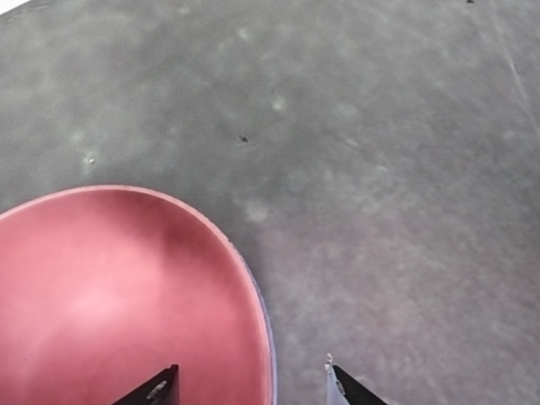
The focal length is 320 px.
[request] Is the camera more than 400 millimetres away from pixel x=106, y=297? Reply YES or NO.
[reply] NO
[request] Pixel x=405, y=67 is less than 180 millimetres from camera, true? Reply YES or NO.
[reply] NO
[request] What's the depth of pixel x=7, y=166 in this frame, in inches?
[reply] 9.8 inches
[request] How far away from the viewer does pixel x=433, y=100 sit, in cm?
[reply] 22.9 centimetres
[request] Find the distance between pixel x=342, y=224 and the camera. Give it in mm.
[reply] 207 millimetres
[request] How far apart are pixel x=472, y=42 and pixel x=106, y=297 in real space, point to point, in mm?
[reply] 307 millimetres
